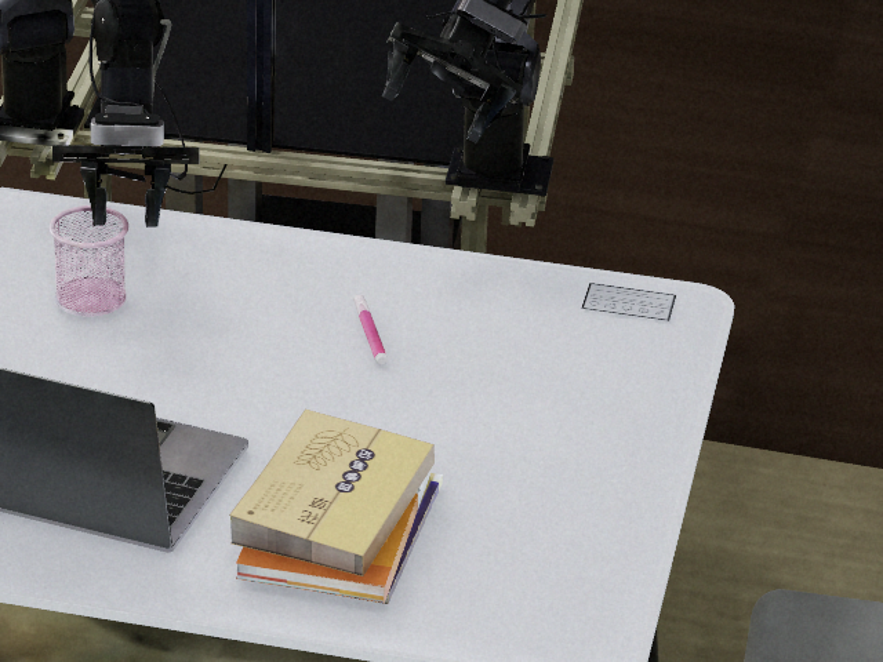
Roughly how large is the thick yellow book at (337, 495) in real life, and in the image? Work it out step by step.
Real size ~ 14.8 cm
Opposite edges: (260, 474), (403, 513)
Size in pixels = sqrt((403 - 260)**2 + (513 - 474)**2) = 148 px
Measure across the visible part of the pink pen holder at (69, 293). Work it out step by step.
Real size ~ 7.6 cm
Opposite edges: (55, 261), (123, 261)
Size in pixels = 123 - 55 = 68 px
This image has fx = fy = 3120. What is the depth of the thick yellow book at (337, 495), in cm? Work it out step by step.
Distance from the camera = focal length * real size / size in pixels = 3120 * 14.8 / 148 = 312.0 cm
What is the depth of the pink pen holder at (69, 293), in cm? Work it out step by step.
Distance from the camera = focal length * real size / size in pixels = 3120 * 7.6 / 68 = 348.7 cm
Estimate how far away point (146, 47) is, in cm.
343.5
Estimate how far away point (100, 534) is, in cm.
313.1
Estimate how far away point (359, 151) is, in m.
3.90
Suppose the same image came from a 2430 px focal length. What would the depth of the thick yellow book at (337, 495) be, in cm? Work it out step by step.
Distance from the camera = focal length * real size / size in pixels = 2430 * 14.8 / 148 = 243.0 cm
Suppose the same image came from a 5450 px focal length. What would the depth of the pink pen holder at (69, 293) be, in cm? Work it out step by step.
Distance from the camera = focal length * real size / size in pixels = 5450 * 7.6 / 68 = 609.1 cm
